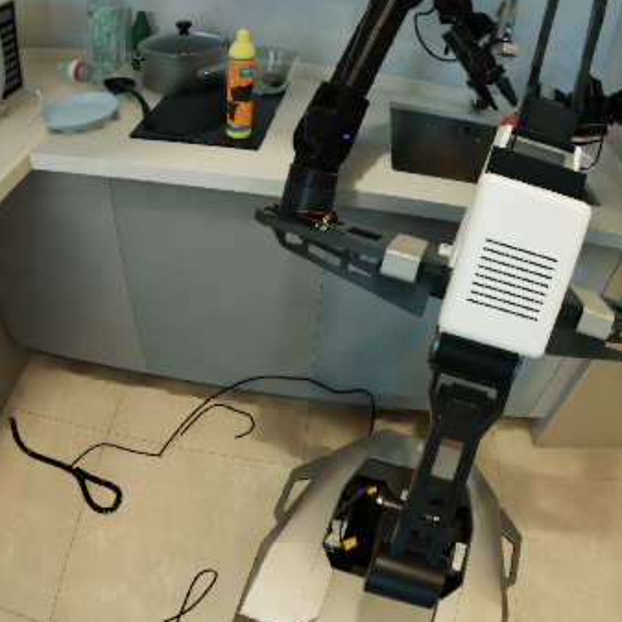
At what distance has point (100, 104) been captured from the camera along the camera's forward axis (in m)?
1.15

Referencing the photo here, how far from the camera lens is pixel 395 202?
3.181 ft

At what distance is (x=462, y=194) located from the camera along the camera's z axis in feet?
3.24

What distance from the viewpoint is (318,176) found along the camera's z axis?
0.77m

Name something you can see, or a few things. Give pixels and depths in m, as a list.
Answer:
- cabinet door (192, 272): 1.191 m
- pale blue plate (71, 113): 1.112 m

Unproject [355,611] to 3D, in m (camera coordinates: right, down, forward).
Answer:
(0.073, 0.640, 0.968)

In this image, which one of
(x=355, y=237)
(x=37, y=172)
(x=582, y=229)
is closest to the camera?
(x=582, y=229)

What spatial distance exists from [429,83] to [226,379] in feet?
3.37

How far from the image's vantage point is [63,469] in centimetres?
135.3

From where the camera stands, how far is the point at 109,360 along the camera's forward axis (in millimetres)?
1485

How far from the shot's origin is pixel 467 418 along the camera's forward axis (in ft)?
2.58

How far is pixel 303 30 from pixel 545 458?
4.920 feet

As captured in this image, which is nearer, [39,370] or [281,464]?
[281,464]

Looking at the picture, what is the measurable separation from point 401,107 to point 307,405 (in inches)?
36.87

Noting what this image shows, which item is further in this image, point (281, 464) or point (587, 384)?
point (281, 464)

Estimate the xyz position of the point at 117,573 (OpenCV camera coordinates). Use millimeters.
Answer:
(-520, 684, 1175)

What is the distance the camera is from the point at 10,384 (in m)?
1.50

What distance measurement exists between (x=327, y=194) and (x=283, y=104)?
1.838ft
